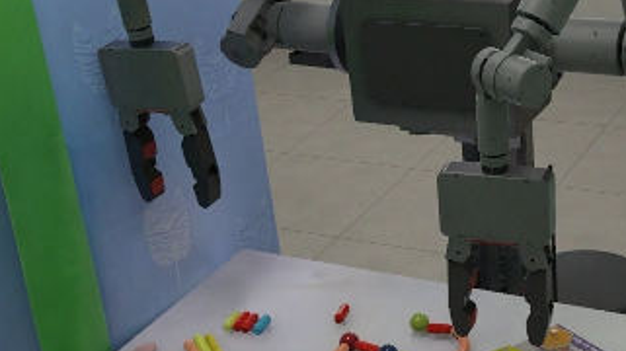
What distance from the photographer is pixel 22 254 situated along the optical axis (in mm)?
1937

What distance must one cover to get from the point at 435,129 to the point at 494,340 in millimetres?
387

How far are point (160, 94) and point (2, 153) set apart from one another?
0.284m

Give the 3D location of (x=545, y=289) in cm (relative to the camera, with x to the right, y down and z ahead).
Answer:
(36.1, 17.8, 176.7)

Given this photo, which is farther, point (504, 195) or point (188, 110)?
point (188, 110)

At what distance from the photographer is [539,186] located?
5.551 feet

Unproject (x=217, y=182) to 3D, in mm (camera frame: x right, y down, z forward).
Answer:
(-169, 12, 2084)

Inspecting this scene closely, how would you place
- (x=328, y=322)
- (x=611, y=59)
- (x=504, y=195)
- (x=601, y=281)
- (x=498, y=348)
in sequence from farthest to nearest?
(x=601, y=281) > (x=328, y=322) > (x=498, y=348) > (x=611, y=59) > (x=504, y=195)

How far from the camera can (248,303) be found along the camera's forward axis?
2245 mm

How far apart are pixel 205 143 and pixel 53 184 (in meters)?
0.264

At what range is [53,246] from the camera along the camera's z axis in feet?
6.581

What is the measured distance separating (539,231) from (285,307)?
650 mm

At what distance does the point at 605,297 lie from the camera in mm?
2611

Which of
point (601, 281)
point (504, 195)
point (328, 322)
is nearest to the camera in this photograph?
point (504, 195)

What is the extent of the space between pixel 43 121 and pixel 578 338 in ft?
3.142

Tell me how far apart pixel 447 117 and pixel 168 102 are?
482 millimetres

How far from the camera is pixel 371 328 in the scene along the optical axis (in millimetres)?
2100

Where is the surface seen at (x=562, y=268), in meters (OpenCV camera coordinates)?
(0.607, 0.225, 2.760)

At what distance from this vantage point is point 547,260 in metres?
1.769

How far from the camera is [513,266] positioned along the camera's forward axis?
95.36 inches

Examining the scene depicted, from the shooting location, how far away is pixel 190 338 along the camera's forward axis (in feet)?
7.071

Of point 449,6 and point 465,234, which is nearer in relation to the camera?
point 465,234
